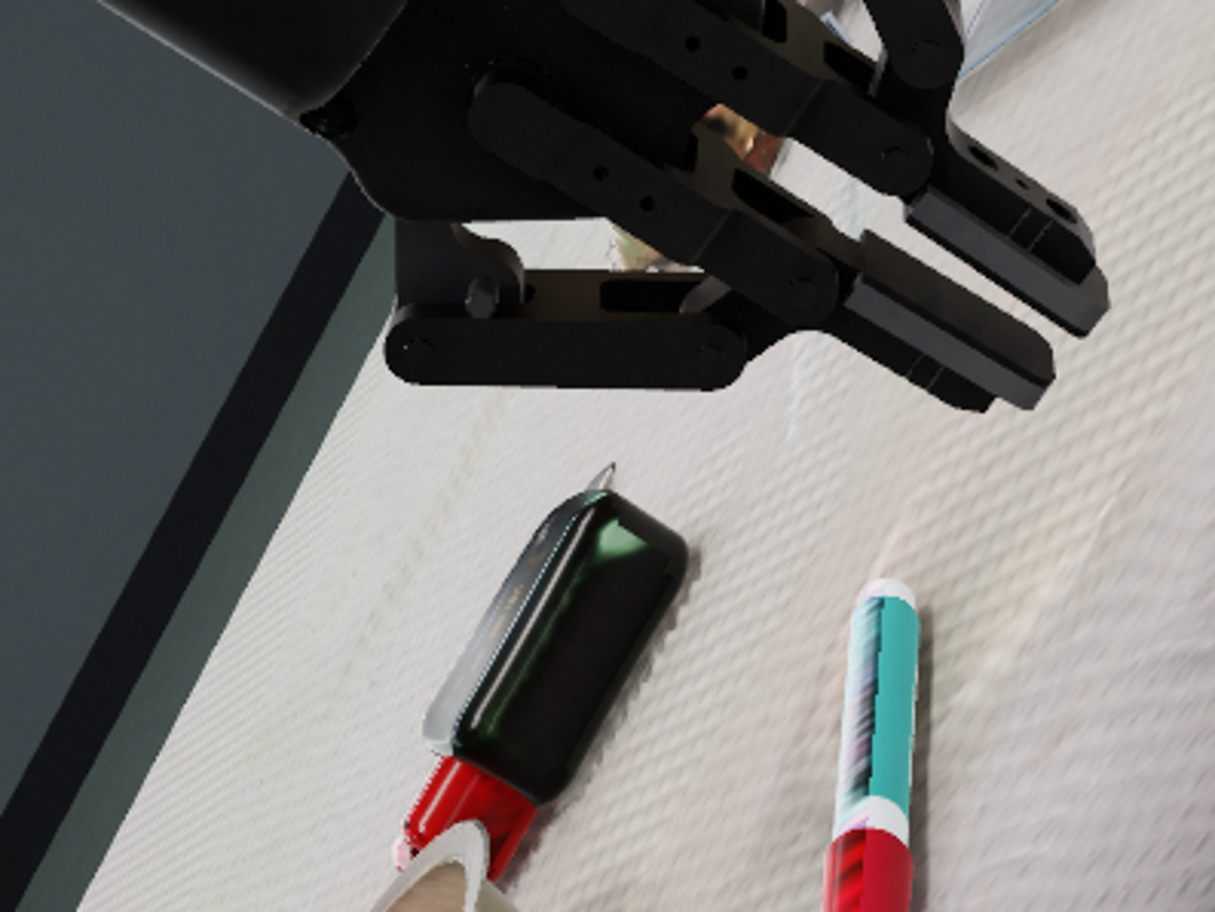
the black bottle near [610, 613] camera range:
4.0ft
